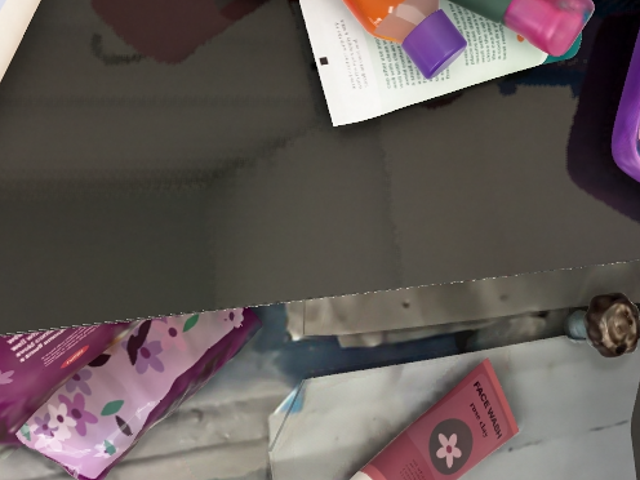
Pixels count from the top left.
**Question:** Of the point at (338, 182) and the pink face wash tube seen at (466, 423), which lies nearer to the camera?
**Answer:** point at (338, 182)

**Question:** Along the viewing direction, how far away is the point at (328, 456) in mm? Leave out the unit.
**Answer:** 737

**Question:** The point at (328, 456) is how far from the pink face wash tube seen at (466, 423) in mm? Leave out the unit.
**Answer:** 109

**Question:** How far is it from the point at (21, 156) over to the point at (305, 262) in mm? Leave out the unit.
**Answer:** 123

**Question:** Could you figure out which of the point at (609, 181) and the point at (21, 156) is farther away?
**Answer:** point at (609, 181)

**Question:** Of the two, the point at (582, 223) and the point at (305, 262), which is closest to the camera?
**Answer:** point at (305, 262)

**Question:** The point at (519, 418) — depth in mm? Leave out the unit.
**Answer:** 815

